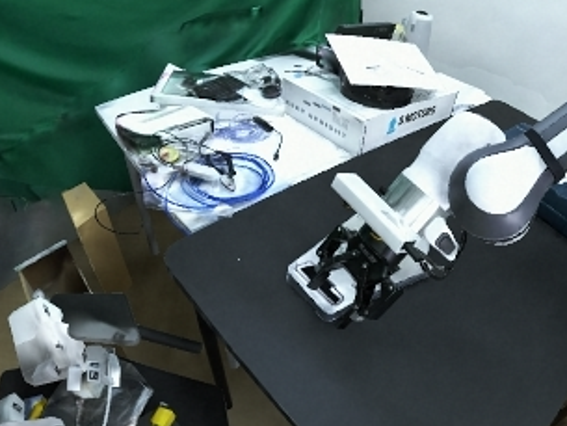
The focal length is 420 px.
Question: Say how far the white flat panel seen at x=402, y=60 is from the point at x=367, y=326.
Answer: about 0.778 m

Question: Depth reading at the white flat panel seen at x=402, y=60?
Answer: about 1.085 m

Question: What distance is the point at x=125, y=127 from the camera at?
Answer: about 1.067 m

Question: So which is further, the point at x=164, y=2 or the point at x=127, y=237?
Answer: the point at x=127, y=237

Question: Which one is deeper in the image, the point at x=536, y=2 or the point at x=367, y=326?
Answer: the point at x=536, y=2

